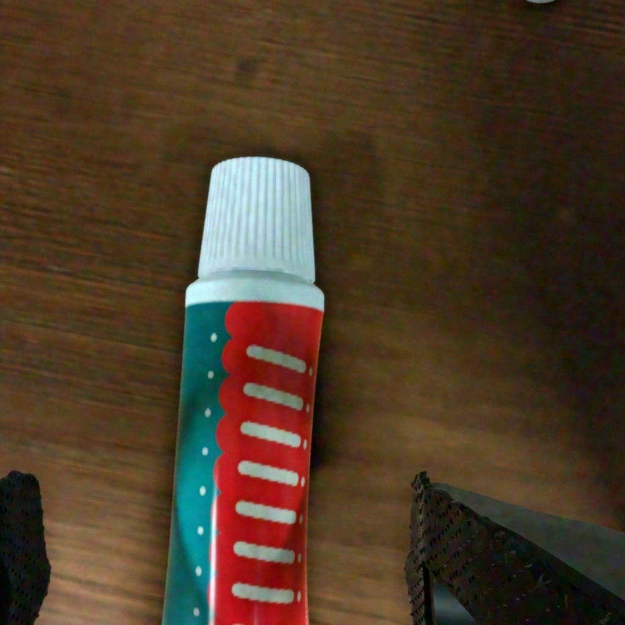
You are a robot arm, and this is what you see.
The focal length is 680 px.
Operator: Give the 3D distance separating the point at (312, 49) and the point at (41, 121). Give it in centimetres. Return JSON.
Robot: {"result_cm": 4.9}
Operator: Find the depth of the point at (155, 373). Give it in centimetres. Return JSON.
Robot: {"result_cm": 11.2}
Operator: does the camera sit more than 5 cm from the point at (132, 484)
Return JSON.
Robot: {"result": true}
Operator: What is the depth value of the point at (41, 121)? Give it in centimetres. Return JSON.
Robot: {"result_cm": 11.9}
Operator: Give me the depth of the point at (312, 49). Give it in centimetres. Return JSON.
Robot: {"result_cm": 12.1}
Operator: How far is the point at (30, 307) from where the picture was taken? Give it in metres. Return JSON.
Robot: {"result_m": 0.114}
